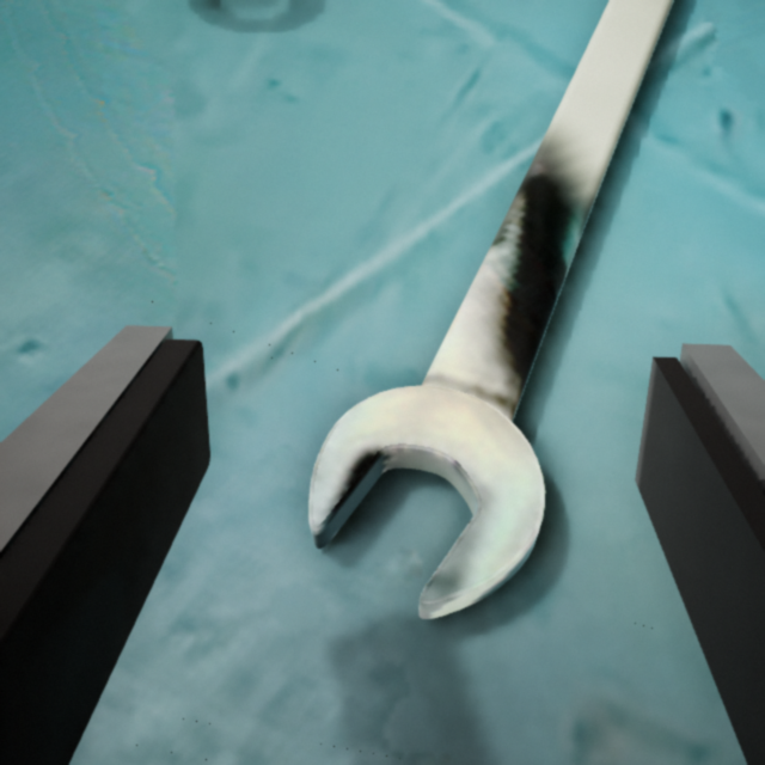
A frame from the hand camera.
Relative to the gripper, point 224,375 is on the left.
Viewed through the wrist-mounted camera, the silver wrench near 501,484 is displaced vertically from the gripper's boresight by two centimetres down.
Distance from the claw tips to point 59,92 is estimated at ten centimetres.
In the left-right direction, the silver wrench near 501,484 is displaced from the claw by one centimetre to the right.
